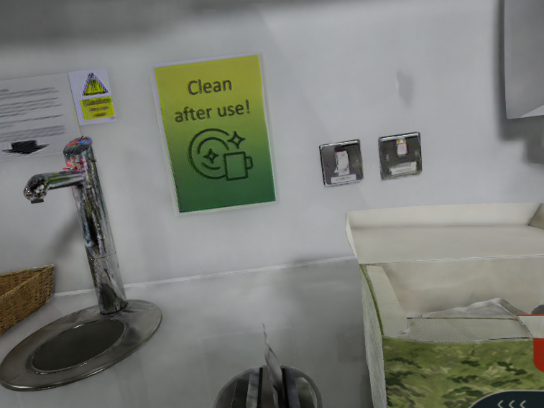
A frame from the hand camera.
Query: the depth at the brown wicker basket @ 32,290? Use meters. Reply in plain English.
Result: The z-distance from the camera to the brown wicker basket @ 32,290 is 0.586 m.
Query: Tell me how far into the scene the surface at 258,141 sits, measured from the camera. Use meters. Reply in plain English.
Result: The picture puts the surface at 258,141 at a depth of 0.621 m.
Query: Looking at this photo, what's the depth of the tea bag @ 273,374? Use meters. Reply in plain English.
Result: The distance from the camera to the tea bag @ 273,374 is 0.158 m.
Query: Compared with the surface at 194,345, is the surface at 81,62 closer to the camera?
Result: no
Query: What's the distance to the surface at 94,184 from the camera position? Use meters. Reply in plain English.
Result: The camera sees the surface at 94,184 at a depth of 0.516 m.
